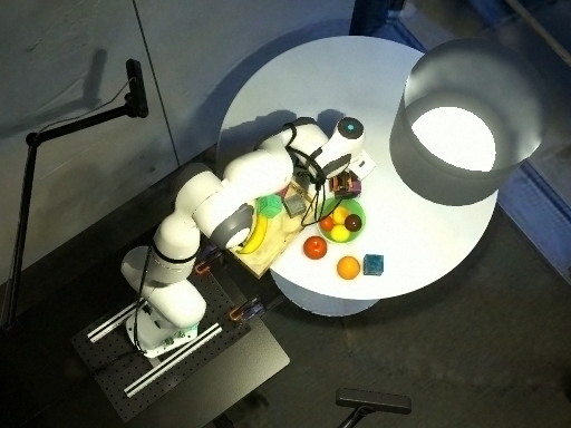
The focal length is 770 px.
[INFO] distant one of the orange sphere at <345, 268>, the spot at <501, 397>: the spot at <501, 397>
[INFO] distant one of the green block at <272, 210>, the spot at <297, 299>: the spot at <297, 299>
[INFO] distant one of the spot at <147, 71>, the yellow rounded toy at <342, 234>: the spot at <147, 71>
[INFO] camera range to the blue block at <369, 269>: 8 ft
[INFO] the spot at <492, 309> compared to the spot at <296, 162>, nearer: the spot at <296, 162>
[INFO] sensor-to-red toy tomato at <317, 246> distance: 8 ft
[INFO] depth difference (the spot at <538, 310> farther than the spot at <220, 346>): 4 ft
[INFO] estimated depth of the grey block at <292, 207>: 8 ft
